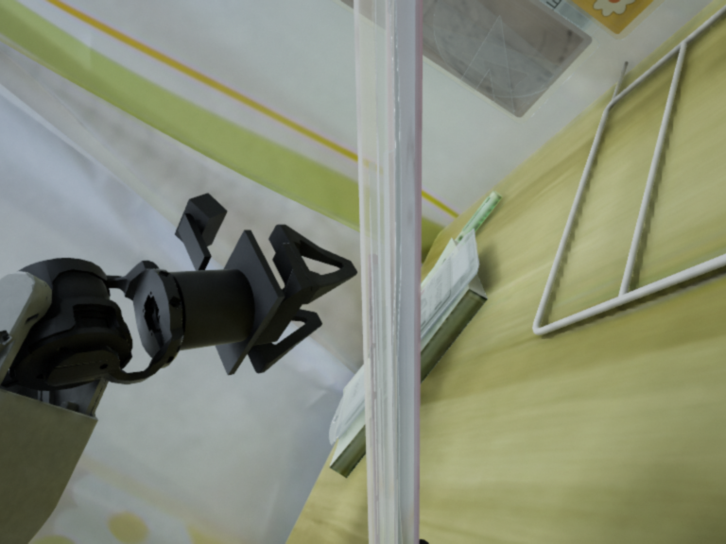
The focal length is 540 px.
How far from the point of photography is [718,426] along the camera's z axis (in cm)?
16.7

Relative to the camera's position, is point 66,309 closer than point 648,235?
No

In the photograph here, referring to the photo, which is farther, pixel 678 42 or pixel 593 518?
pixel 678 42

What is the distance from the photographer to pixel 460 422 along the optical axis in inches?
13.07

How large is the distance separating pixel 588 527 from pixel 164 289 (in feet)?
0.919

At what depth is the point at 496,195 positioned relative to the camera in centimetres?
52.3

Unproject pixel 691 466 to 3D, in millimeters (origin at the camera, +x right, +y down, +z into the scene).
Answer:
(104, 61, 168)

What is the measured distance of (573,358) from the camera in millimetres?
261

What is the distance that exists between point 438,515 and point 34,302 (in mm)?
251

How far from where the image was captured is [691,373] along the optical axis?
0.189m

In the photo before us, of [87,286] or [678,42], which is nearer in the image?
[87,286]

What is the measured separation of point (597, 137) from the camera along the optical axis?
38.1 cm

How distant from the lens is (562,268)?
32.5 centimetres

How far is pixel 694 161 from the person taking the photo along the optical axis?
0.262 metres

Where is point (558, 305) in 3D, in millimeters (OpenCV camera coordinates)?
(111, 19, 304)

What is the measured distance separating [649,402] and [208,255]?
328mm

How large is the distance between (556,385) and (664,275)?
0.071 metres
